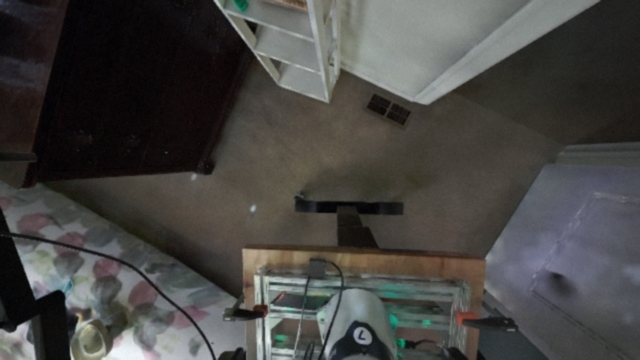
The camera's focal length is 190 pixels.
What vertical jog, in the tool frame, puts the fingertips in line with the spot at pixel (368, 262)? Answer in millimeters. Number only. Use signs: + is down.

69

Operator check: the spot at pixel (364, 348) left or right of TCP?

right

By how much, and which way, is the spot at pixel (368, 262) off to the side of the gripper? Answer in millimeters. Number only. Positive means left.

-112

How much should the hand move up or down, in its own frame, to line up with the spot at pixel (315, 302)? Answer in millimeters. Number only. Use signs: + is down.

159

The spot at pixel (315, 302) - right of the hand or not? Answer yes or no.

no

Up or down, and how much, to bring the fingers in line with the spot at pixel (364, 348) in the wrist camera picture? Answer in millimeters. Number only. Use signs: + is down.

165

